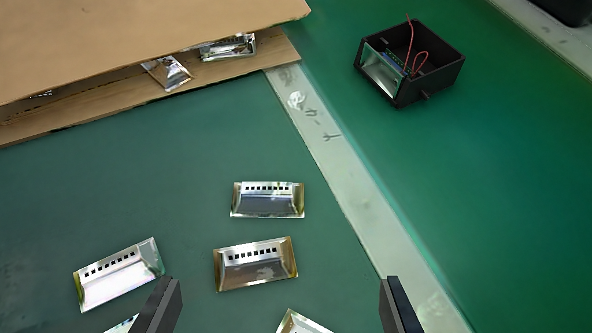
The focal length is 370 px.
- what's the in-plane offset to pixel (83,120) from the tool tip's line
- 207 millimeters to the left, then 5 millimeters up
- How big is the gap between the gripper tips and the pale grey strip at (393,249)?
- 175 millimeters
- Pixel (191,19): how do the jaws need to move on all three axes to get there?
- 109 millimeters to the left, then 99 millimeters up, then 324 millimeters forward
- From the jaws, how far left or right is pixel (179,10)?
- 126 millimeters to the left
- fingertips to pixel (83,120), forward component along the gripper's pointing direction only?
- 245 millimeters
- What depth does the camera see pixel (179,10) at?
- 425 millimeters
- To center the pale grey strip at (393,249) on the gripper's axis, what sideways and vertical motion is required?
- 86 millimeters to the right, then 72 millimeters down
